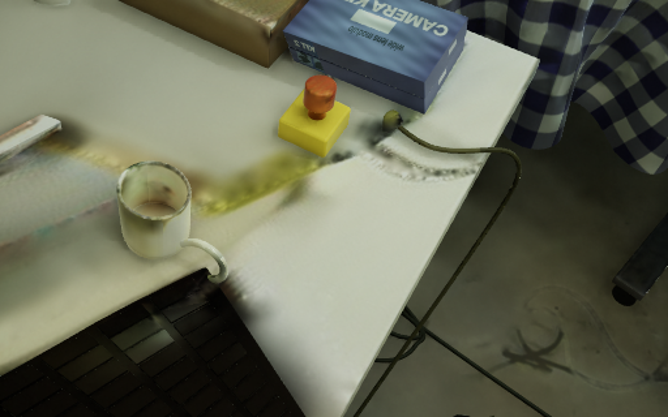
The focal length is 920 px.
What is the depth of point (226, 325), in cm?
98.1
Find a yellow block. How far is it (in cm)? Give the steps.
Position in the image: (322, 121)
Opposite edges: (294, 100), (341, 132)
Size in the image = √((341 - 294)² + (132 - 100)²) = 57 px
True size ≈ 7.2 cm
Depth = focal length · true size / size in the image = 920 · 7.2 / 57 = 116.2 cm
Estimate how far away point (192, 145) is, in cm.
114.0
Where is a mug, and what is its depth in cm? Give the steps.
Position in the image: (145, 218)
Opposite edges: (129, 246), (190, 217)
Size in the image = √((190 - 129)² + (246 - 217)²) = 68 px
True size ≈ 7.7 cm
Depth = focal length · true size / size in the image = 920 · 7.7 / 68 = 104.2 cm
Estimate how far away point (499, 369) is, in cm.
184.9
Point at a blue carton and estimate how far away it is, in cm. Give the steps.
Position in the image: (351, 29)
Opposite edges: (306, 3), (449, 59)
Size in the image = √((449 - 306)² + (59 - 3)²) = 154 px
True size ≈ 20.4 cm
Depth = focal length · true size / size in the image = 920 · 20.4 / 154 = 121.9 cm
